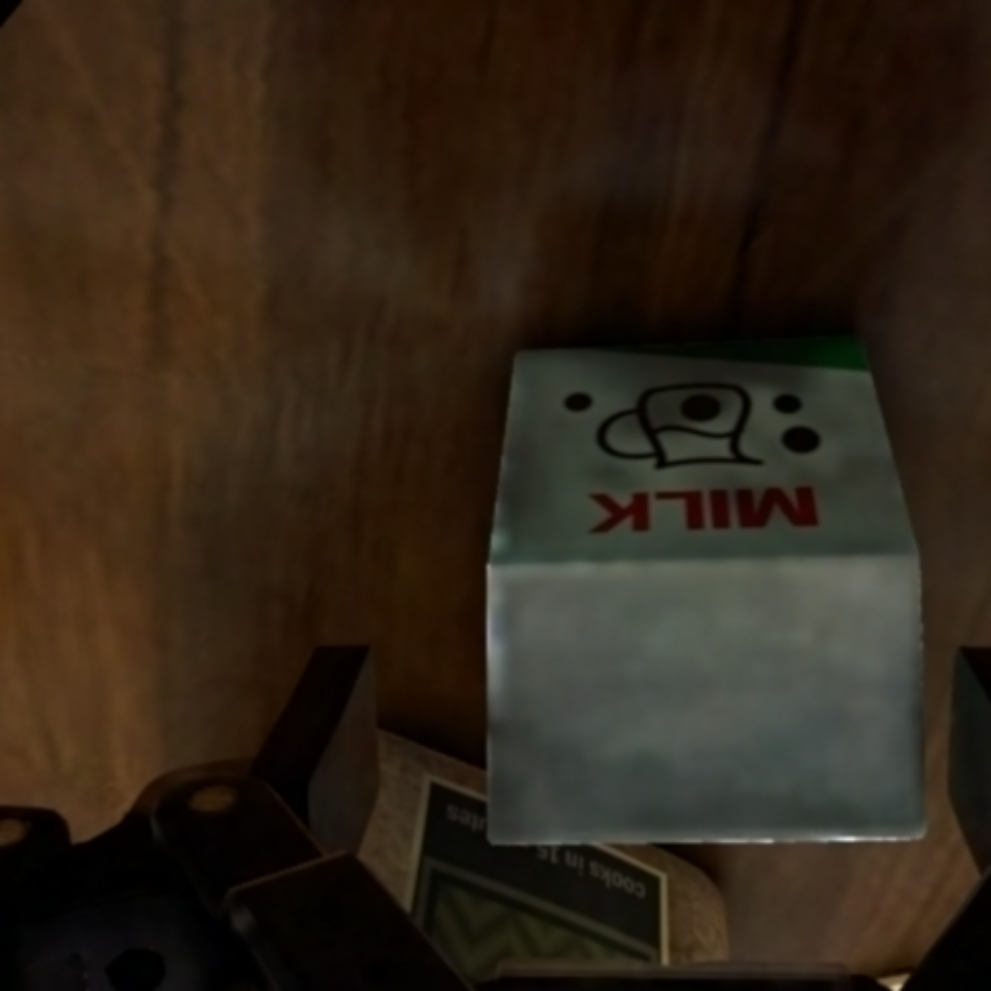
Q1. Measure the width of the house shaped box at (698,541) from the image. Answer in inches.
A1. 2.0 in

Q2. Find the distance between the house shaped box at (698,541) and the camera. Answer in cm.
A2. 17.2 cm

